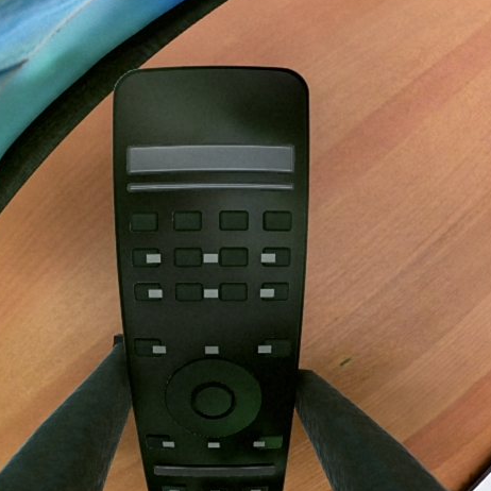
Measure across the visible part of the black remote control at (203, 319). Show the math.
Physical size ≈ 4.2 cm
Edge pixels: (121, 319), (302, 319)
Size in pixels = 302 - 121 = 181 px
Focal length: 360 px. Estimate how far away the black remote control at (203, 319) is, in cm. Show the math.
Distance from the camera = focal length · physical size / size in pixels = 360 · 4.2 / 181 = 8.4 cm
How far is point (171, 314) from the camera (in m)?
0.080
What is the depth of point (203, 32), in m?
0.115
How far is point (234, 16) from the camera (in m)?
0.113
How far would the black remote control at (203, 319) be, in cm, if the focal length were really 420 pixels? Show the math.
Distance from the camera = focal length · physical size / size in pixels = 420 · 4.2 / 181 = 9.7 cm
